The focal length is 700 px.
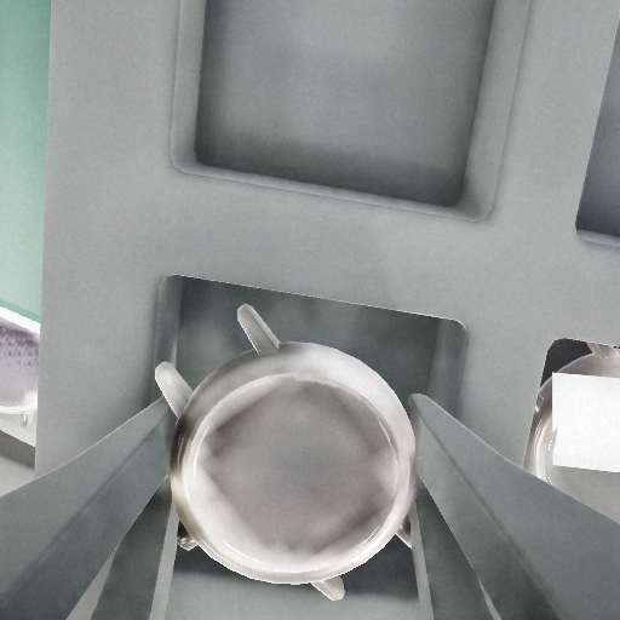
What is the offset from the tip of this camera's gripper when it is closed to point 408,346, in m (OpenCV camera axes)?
(0.023, -0.012, 0.022)

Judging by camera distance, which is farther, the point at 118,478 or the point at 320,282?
the point at 320,282

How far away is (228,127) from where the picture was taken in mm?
135

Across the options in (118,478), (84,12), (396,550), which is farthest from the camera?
(396,550)

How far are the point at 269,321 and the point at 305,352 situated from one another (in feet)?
0.122

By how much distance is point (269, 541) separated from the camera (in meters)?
0.112

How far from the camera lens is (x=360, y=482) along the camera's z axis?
0.111m

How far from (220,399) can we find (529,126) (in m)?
0.065

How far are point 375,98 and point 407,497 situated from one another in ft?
0.242

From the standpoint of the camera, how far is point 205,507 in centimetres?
11.1

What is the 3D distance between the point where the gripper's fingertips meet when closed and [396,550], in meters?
0.043

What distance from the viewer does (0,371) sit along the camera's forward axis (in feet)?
0.821

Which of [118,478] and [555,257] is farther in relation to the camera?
[555,257]

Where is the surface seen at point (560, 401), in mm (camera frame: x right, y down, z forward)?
(48, 18, 134)

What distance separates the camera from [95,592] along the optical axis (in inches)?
5.13

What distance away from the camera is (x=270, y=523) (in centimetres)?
11.2

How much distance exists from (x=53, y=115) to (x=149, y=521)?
6.5 centimetres

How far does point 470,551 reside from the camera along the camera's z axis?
80mm

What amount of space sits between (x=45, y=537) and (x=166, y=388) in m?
0.045

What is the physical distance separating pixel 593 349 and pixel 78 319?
3.82 inches

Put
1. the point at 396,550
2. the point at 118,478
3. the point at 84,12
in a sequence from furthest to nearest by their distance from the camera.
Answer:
the point at 396,550 > the point at 84,12 > the point at 118,478

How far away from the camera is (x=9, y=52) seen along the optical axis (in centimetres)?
14.1

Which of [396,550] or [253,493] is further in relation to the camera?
[396,550]

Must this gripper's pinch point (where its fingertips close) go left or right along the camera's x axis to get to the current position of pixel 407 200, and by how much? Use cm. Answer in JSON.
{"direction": "right", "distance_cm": 2.2}

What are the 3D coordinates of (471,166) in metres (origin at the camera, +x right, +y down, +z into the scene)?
(0.031, -0.027, 0.132)

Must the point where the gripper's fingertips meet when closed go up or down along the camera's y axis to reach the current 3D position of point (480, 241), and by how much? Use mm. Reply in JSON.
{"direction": "up", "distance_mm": 31}

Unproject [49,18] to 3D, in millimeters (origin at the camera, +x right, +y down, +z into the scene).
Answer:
(-52, -58, 140)
